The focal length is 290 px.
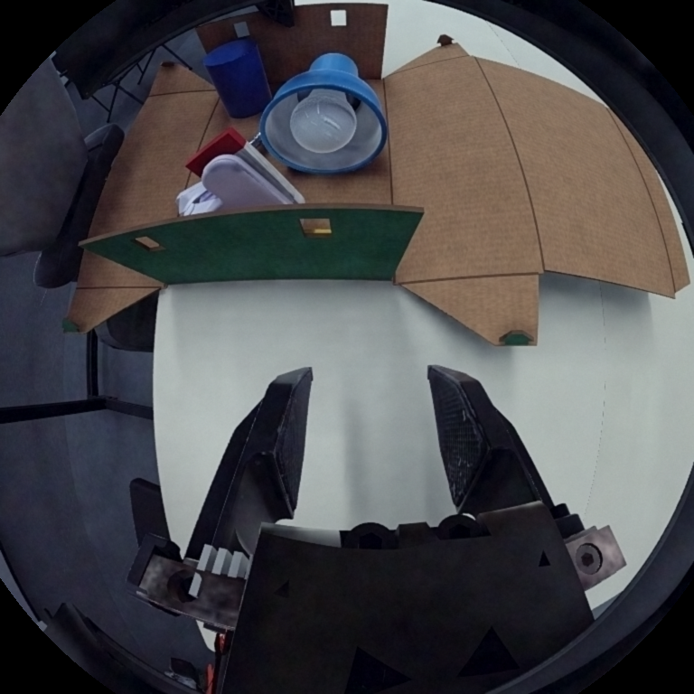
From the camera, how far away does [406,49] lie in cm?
22.3

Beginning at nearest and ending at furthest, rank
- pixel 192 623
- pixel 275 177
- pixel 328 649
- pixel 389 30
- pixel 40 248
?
pixel 328 649 < pixel 275 177 < pixel 40 248 < pixel 389 30 < pixel 192 623

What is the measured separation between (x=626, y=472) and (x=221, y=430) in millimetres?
407

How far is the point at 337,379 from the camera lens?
197 mm

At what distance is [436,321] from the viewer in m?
0.20

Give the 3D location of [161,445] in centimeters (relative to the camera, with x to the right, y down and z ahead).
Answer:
(-15.5, 8.2, 19.5)

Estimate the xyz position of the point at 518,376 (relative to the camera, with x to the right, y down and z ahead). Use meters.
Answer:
(0.133, 0.023, 0.195)

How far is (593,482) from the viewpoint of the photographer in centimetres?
18.6

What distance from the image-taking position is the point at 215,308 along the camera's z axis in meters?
0.20

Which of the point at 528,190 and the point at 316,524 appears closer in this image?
the point at 528,190

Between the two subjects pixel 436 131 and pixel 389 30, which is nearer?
pixel 436 131

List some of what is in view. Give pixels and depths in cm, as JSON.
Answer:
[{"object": "desk lamp", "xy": [304, 111], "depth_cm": 14.2}, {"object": "pen cup", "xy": [224, 70], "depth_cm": 14.6}]

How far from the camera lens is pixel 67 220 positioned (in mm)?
182

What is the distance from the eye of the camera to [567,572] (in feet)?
0.05

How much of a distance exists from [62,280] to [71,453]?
5.045 feet

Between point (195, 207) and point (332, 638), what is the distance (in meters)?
0.20

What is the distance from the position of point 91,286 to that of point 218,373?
151mm

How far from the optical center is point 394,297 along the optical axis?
20.0 cm
